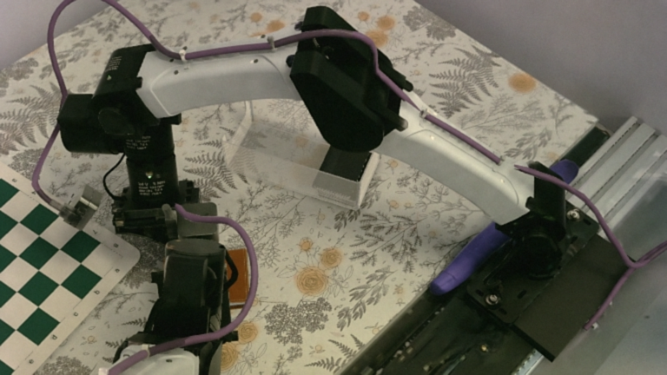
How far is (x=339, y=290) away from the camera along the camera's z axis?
1.010 meters

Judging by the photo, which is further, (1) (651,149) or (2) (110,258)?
(1) (651,149)

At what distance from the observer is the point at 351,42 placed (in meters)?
0.787

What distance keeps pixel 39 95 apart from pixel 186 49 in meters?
0.466

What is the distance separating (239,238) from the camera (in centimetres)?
105.2

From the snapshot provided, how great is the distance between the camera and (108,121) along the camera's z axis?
836 millimetres

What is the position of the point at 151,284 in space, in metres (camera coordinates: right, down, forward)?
(-0.230, 0.123, 1.011)

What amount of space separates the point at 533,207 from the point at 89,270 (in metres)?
0.556

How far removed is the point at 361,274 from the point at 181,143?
1.079 ft

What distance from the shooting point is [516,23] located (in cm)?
124.1

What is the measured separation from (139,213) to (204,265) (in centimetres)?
22.8

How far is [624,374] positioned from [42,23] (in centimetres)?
97.4

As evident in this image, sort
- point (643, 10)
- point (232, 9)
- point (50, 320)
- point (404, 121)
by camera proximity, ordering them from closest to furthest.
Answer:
point (404, 121)
point (50, 320)
point (643, 10)
point (232, 9)

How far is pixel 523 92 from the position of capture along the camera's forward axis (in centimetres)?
120.8

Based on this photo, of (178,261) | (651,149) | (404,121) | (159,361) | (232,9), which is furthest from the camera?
(232,9)

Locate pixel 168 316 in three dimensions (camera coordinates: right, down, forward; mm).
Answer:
(-151, 118, 731)

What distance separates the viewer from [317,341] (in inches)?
38.19

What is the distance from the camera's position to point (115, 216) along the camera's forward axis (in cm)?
92.0

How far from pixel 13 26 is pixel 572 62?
0.844 m

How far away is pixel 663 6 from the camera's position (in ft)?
3.391

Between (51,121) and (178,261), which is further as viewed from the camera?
(51,121)

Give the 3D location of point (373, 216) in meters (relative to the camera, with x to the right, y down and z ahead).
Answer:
(0.053, 0.039, 1.075)
